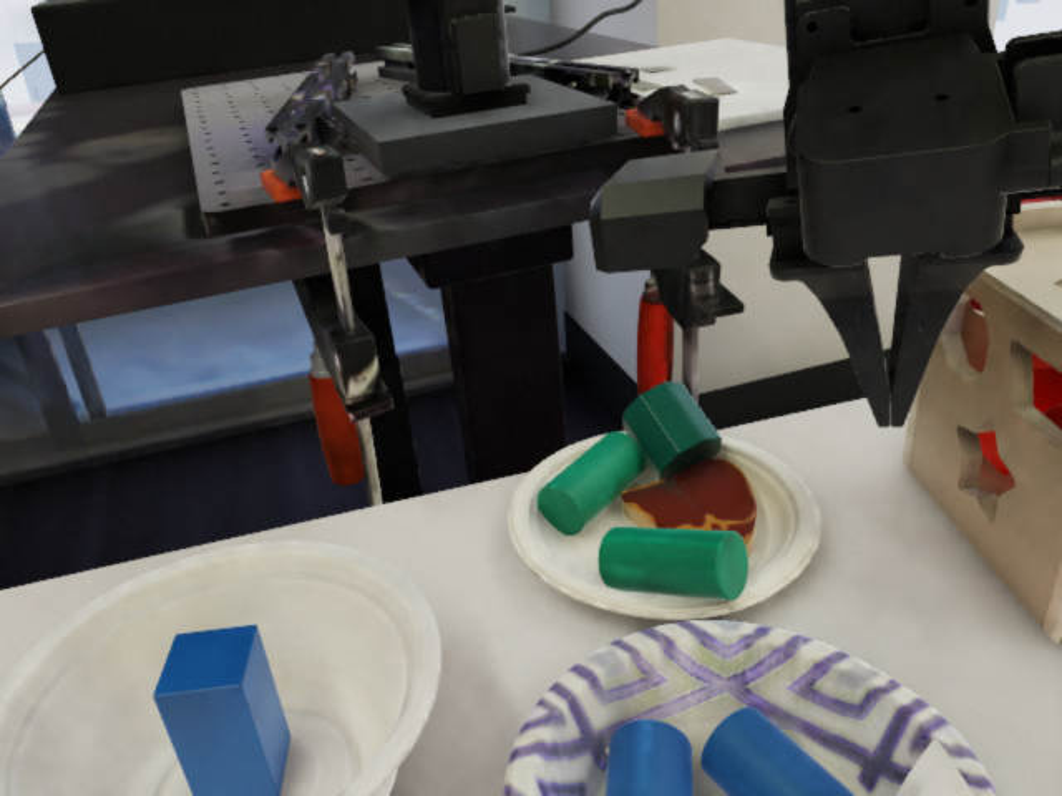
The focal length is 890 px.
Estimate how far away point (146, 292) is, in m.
0.418
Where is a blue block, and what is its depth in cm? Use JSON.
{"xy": [226, 710], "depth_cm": 29.8}
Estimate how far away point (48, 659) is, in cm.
32.1
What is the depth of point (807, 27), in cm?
24.9
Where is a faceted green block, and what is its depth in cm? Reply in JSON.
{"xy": [677, 443], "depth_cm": 45.4}
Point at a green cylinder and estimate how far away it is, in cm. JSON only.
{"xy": [606, 461], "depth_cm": 45.5}
